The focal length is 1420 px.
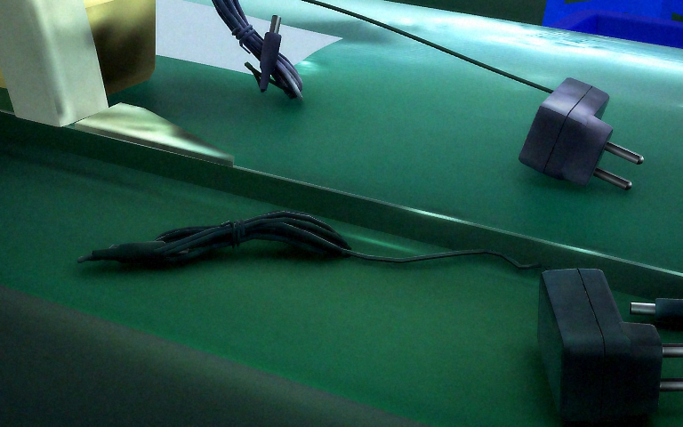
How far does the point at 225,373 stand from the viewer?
0.537 meters

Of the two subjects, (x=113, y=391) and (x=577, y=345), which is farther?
(x=113, y=391)

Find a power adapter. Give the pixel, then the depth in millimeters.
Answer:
(574, 114), 666 millimeters

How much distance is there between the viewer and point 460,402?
518 mm

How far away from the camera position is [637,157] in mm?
667

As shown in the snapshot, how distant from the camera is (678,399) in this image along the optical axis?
52.2 centimetres

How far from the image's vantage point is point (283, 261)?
0.630 m

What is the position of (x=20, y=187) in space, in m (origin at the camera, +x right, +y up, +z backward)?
(-0.161, 0.013, -0.709)

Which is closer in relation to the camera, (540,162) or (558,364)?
(558,364)

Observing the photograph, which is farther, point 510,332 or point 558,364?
point 510,332

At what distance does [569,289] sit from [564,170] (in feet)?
0.510

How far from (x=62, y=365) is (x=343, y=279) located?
0.133 metres

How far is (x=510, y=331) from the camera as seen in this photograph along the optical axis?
57.1cm

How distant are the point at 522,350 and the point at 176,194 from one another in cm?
22.1

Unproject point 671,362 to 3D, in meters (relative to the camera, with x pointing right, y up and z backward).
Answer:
(0.128, -0.058, -0.549)

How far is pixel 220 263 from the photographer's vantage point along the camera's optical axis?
24.71 inches

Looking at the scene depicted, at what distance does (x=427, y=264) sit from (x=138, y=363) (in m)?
0.149

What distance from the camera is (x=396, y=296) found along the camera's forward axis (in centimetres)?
59.9
